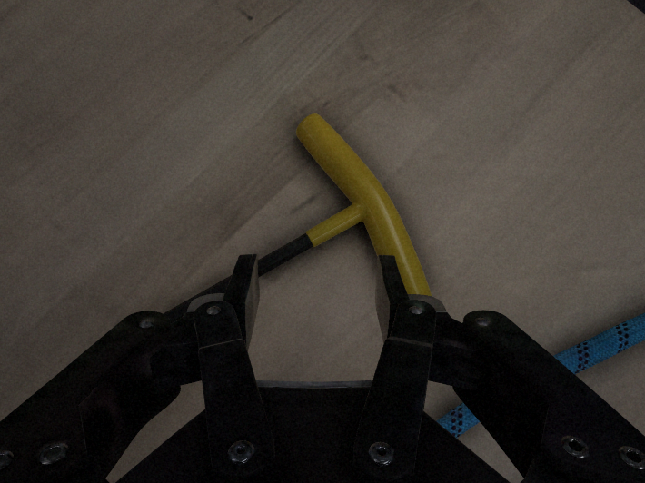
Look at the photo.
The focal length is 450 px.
<question>Estimate how far the point at 344,433 lies from the yellow wrench at 383,222 in the physical scene. Reply in plain English.</question>
<answer>That's roughly 0.166 m.</answer>
<question>Give me the depth of the blue rope at 583,359. Reply in plain English.</question>
<answer>That's 0.244 m.</answer>
<question>What's the depth of the yellow wrench at 383,222 in this frame? Reply in plain English.</question>
<answer>Roughly 0.250 m.</answer>
